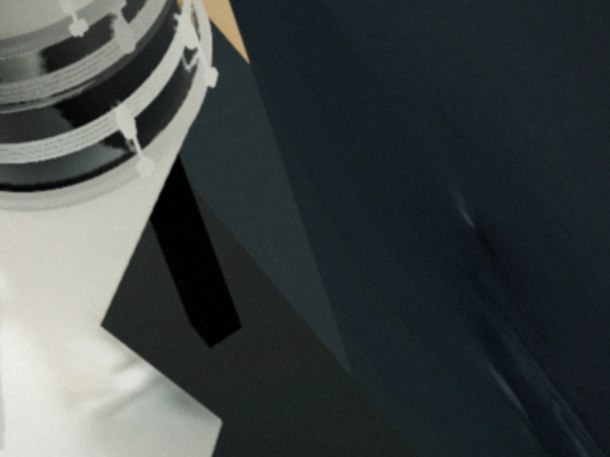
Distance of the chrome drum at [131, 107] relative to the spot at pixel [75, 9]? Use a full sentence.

The distance from the spot at pixel [75, 9] to the chrome drum at [131, 107] is 0.23 m.

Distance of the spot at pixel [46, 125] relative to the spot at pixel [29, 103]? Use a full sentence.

The distance from the spot at pixel [29, 103] to the spot at pixel [46, 125] is 0.05 m.

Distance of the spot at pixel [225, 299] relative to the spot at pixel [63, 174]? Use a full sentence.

The distance from the spot at pixel [63, 174] to the spot at pixel [225, 299] is 0.79 m.

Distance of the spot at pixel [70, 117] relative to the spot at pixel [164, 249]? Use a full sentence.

The distance from the spot at pixel [164, 249] to the spot at pixel [70, 117] is 0.76 m.

